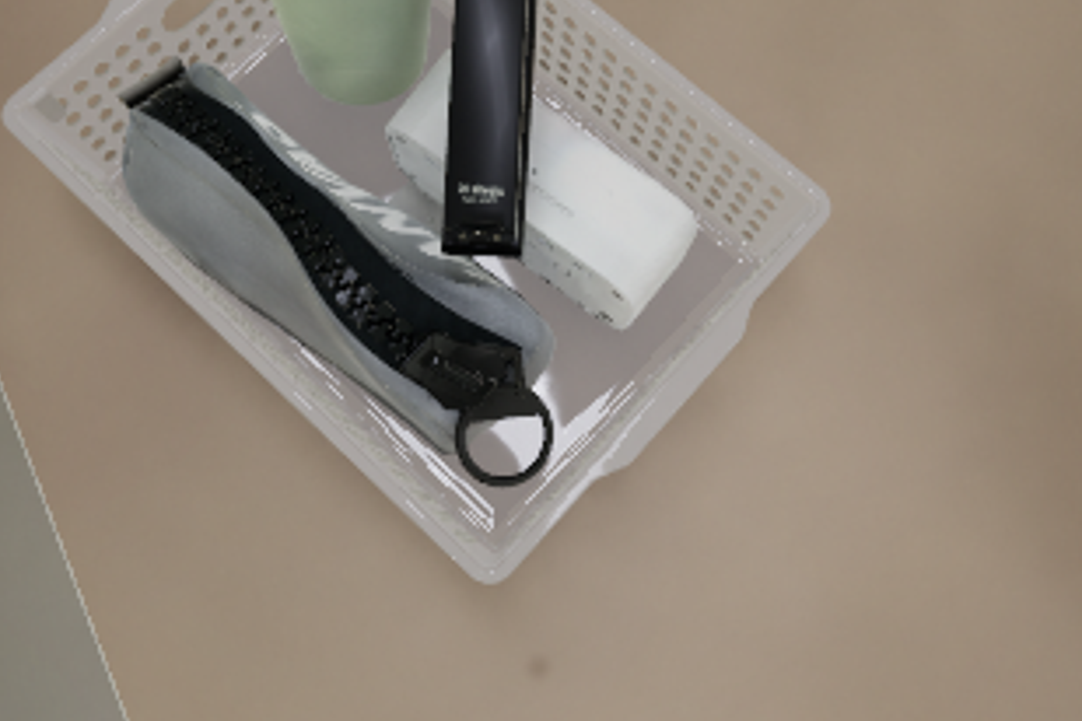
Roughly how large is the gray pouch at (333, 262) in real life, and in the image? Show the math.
Actual span ≈ 22.9 cm
Edges: (119, 100), (552, 428)
Apparent span = √((552 − 119)² + (428 − 100)²) = 543 px
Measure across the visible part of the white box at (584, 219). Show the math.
Actual span ≈ 7.2 cm
Edges: (529, 180), (667, 279)
Apparent span = √((667 − 529)² + (279 − 180)²) = 170 px
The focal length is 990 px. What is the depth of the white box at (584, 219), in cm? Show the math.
Distance = focal length × actual span ÷ apparent span = 990 × 7.2 ÷ 170 = 41.9 cm
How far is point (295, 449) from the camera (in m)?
0.454
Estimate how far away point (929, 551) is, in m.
0.448
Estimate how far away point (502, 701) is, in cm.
42.8
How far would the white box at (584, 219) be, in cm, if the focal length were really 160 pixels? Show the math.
Distance = focal length × actual span ÷ apparent span = 160 × 7.2 ÷ 170 = 6.8 cm
